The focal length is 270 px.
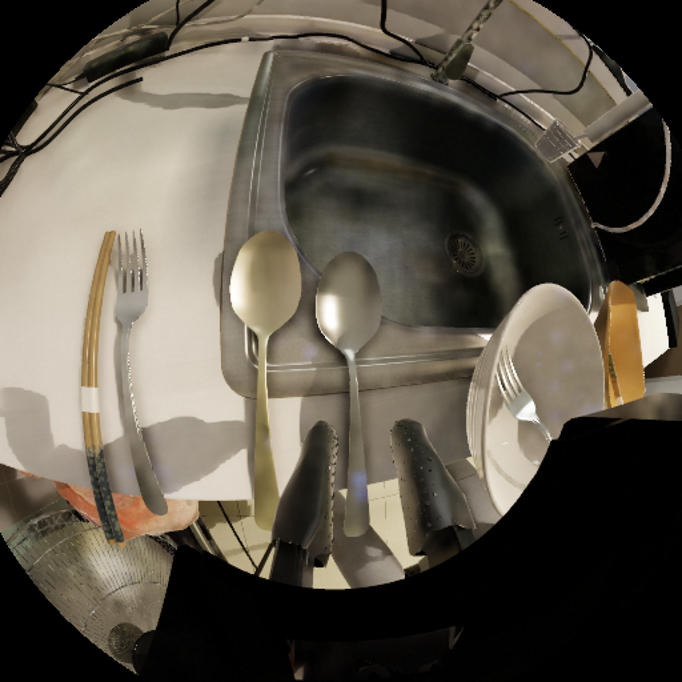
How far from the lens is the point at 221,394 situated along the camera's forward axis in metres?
0.15

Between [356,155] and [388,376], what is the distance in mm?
423

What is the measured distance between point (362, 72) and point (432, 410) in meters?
0.42

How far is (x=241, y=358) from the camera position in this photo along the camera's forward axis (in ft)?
0.51

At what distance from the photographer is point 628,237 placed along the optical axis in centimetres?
24.9

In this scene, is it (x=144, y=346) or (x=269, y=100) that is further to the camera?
(x=269, y=100)

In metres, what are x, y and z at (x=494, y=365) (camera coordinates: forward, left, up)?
(0.120, -0.077, -0.012)

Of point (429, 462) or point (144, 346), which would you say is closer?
point (429, 462)

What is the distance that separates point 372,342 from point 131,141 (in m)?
0.29

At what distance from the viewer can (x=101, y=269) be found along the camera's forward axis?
0.13 meters

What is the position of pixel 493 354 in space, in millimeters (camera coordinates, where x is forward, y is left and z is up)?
(123, -78, -7)

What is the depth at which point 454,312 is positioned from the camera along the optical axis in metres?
0.44

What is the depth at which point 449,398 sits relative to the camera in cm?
18.7

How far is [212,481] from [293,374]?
0.09 m

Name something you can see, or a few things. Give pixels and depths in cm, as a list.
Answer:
- metal fork (139,301): 14.1 cm
- silver fork (525,404): 17.5 cm
- metal spoon (271,303): 16.3 cm
- silver spoon (337,320): 17.2 cm

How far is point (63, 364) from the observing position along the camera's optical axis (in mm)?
121

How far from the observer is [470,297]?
458 millimetres

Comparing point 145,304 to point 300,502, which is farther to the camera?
point 145,304
